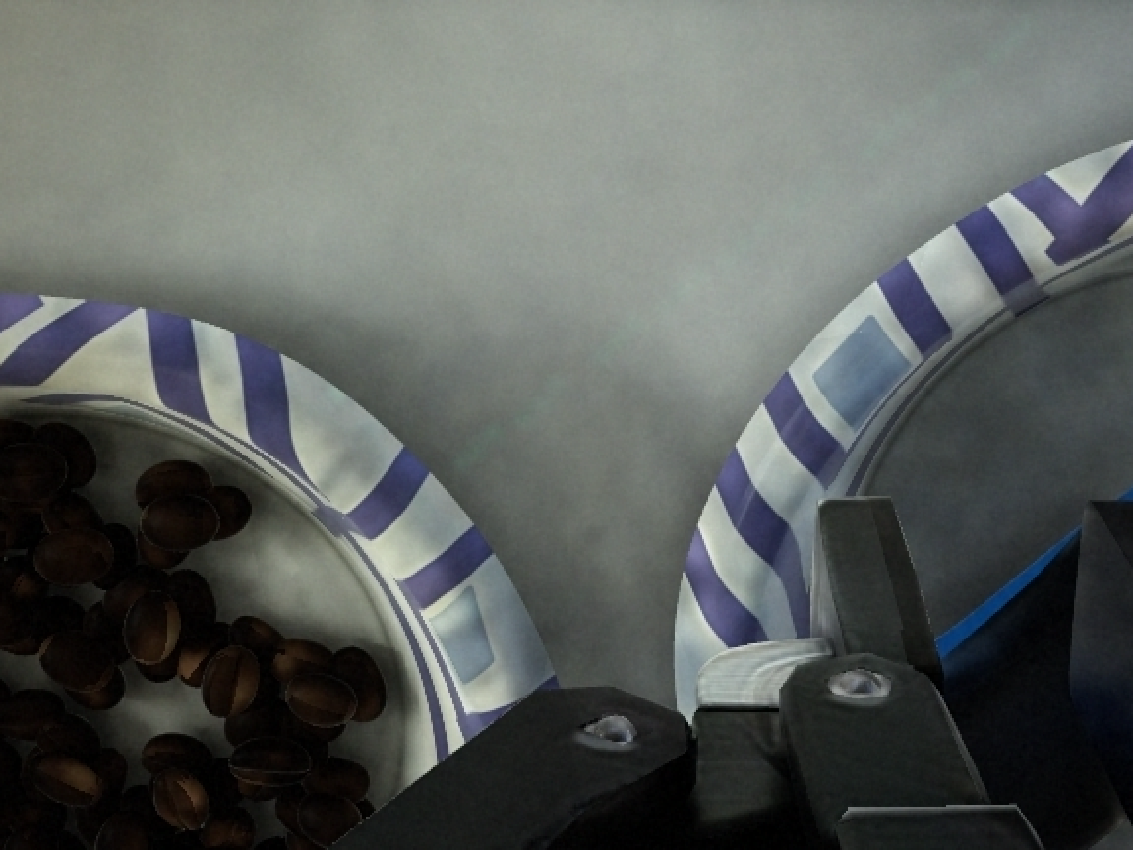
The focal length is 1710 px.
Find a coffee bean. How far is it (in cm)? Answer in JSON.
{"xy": [87, 778], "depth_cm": 24.9}
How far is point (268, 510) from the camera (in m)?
0.247
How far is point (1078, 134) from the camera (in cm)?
23.3
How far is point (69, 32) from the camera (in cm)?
22.5
